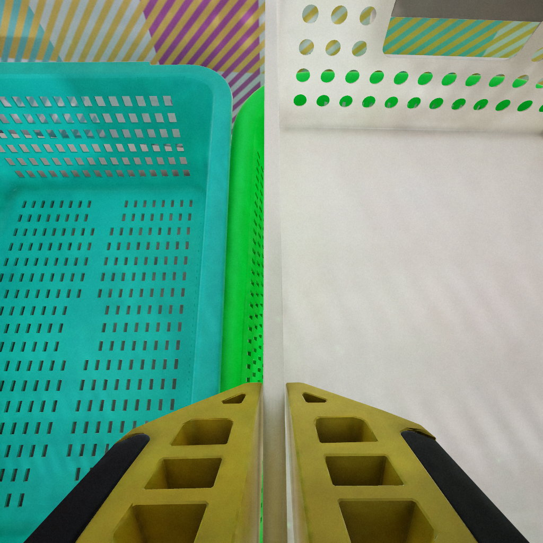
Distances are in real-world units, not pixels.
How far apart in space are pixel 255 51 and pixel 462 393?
282 millimetres

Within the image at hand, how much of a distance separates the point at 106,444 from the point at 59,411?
46 millimetres

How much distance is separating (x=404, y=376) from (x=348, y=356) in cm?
2.9

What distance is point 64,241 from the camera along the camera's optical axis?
300 mm

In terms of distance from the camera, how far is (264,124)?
0.377 ft

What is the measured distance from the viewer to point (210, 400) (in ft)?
0.25

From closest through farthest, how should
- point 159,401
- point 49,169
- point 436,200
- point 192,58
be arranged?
point 436,200
point 159,401
point 192,58
point 49,169

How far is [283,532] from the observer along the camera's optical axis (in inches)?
2.72

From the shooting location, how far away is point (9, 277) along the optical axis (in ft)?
0.94

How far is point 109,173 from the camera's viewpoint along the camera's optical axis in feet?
1.09

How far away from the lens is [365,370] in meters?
0.16

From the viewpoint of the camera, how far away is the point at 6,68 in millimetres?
237

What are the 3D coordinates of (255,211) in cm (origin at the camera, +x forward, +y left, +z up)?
(22.2, 1.1, 4.1)

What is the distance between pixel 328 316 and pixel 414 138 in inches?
5.71

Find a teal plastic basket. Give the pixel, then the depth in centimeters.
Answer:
[210, 164], 20.5 centimeters

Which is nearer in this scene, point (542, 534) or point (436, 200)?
point (542, 534)

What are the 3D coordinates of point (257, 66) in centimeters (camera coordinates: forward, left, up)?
(27.4, 1.2, 17.5)

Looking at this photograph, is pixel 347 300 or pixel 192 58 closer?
pixel 347 300
